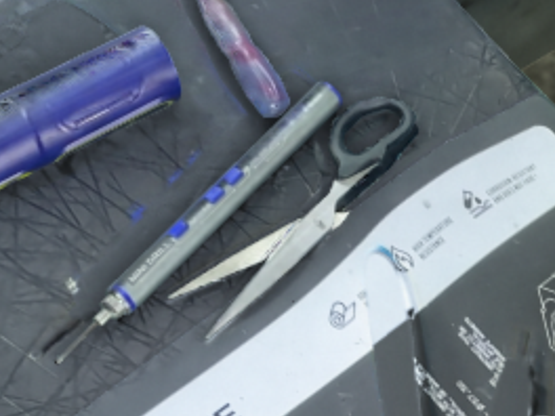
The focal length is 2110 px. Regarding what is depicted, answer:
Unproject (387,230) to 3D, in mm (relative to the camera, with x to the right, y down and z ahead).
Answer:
(52, 10, 1008)

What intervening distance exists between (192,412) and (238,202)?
0.342 feet

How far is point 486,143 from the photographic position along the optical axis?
1030mm

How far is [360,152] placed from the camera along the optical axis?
1.018 metres

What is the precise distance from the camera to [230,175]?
1001mm

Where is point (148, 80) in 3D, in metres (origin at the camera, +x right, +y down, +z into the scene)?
(-0.061, -0.060, 0.999)

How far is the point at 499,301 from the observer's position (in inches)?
39.15

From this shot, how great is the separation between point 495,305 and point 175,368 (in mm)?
152

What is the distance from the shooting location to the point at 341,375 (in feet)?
3.200

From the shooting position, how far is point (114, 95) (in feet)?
3.261

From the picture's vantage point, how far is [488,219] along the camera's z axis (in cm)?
101.3

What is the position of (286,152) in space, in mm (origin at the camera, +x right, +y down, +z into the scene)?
(4, -27, 1011)

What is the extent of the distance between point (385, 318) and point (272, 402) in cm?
6.8

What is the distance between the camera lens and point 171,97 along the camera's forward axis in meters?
1.010

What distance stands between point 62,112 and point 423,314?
193 mm

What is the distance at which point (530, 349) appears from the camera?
98.4cm
